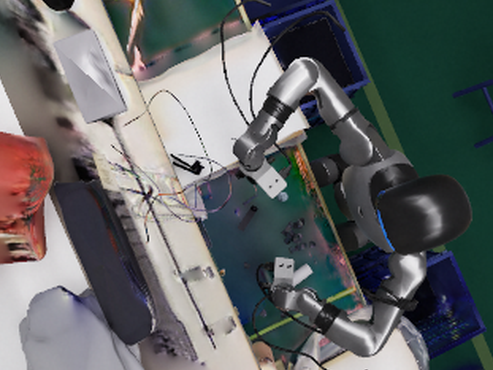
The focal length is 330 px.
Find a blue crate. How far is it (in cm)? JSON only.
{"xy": [443, 269], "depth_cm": 135.5}
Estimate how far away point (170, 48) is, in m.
0.98
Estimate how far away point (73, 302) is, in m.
0.47
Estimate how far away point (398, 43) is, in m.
1.86
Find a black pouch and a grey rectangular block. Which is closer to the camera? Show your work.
Black pouch: pixel (110, 280), depth ≈ 48.0 cm
Grey rectangular block: pixel (102, 94), depth ≈ 53.9 cm
Compare the depths: 48.0 < 53.9
Closer: black pouch
